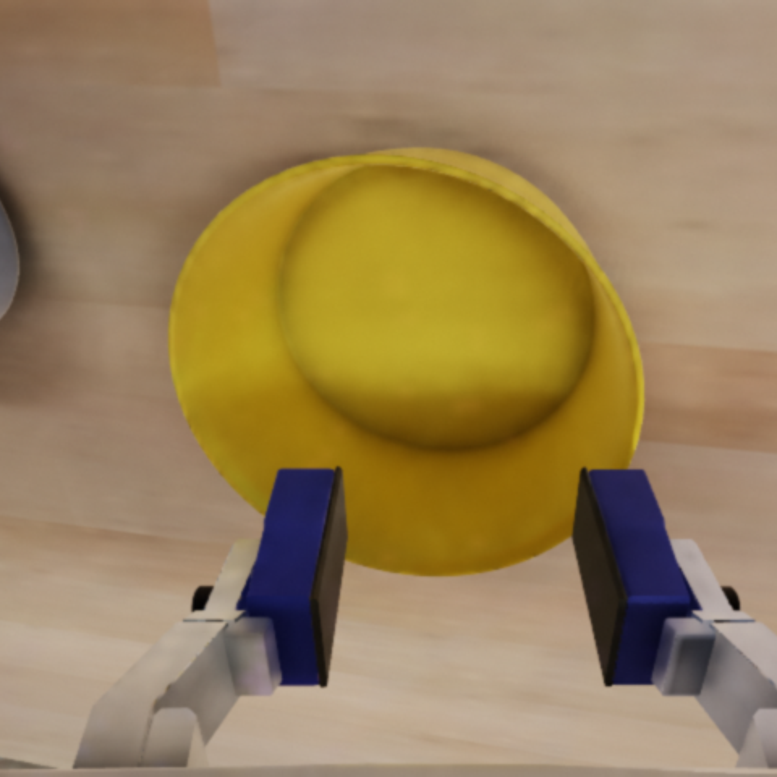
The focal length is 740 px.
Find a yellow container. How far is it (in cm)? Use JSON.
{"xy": [444, 269], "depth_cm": 21.4}
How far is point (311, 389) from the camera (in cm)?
24.2
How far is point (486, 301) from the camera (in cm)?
21.7
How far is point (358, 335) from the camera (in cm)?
23.1
